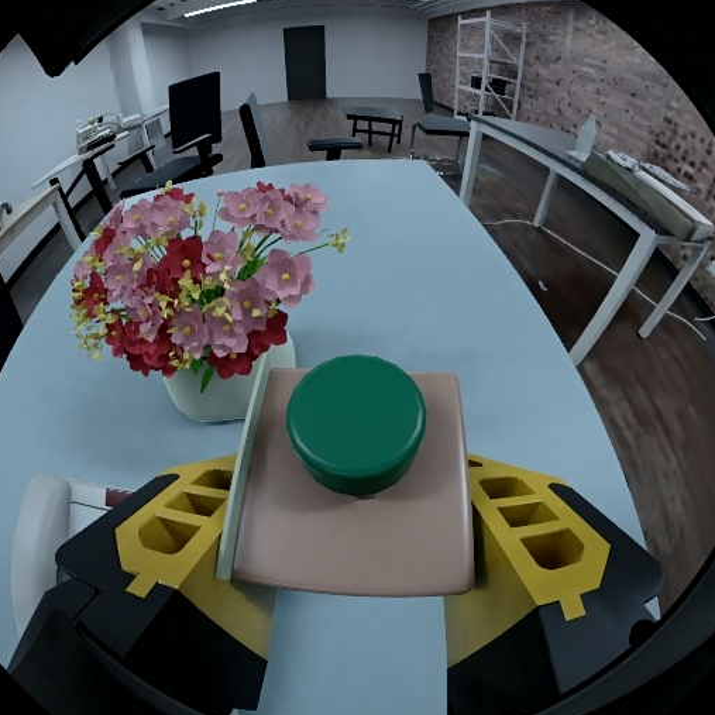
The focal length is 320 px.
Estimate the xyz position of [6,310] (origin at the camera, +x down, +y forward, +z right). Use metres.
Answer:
(-0.122, 0.481, -0.918)

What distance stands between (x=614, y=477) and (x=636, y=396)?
4.522 feet

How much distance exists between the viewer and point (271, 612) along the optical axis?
2.66 inches

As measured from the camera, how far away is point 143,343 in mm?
138

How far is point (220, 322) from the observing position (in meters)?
0.15

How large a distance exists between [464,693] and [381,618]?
0.17 meters

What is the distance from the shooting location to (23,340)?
33.0 cm

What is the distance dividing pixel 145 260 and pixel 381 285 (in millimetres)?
283

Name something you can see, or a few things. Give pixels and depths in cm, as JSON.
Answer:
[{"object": "artificial flowers", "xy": [222, 343], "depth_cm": 14.5}, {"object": "office chair", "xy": [179, 176], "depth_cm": 144.7}, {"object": "table", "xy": [529, 144], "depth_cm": 102.9}]

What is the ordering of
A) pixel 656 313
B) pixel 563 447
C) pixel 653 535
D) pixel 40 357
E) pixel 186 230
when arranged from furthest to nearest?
pixel 656 313
pixel 653 535
pixel 186 230
pixel 40 357
pixel 563 447

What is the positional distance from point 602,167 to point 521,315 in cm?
96.5

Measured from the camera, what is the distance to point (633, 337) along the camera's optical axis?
4.388 ft

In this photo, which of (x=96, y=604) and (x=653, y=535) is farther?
(x=653, y=535)

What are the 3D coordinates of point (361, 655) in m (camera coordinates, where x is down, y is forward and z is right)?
(0.201, 0.154, 0.003)

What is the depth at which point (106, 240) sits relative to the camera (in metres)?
0.13

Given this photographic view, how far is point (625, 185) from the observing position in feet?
2.28

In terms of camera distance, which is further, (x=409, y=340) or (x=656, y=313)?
(x=656, y=313)

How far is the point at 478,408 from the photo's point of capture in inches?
10.85
